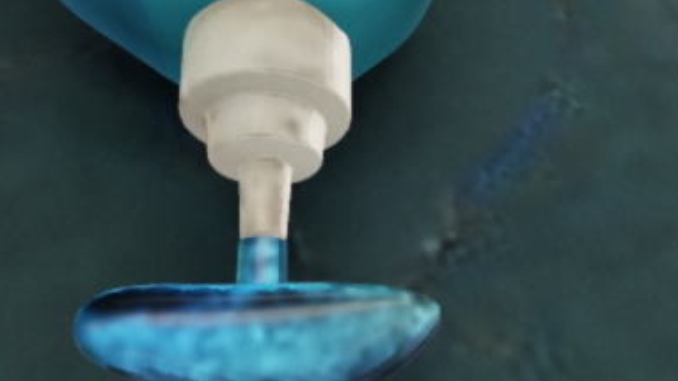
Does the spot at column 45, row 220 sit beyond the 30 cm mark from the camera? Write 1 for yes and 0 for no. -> 0
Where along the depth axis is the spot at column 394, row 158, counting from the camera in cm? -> I'd say 13.4 cm.
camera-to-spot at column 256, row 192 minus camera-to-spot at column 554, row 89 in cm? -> Around -7.5 cm, I think.
